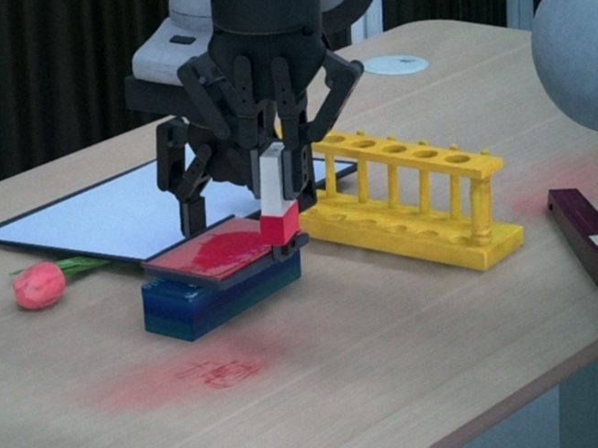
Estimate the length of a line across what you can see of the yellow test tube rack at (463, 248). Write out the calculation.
Physical size ~ 10.6 cm
Opposite edges: (406, 255), (426, 141)
Size in the image = sqrt((426 - 406)**2 + (255 - 141)**2) = 116 px
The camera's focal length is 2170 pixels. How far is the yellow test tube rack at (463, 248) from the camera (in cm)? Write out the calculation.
Depth = focal length * physical size / size in the image = 2170 * 10.6 / 116 = 198.3 cm
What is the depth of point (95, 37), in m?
2.584
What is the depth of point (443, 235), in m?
1.870
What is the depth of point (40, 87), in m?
2.589
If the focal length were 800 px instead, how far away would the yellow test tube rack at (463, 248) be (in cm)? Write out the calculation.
Depth = focal length * physical size / size in the image = 800 * 10.6 / 116 = 73.1 cm
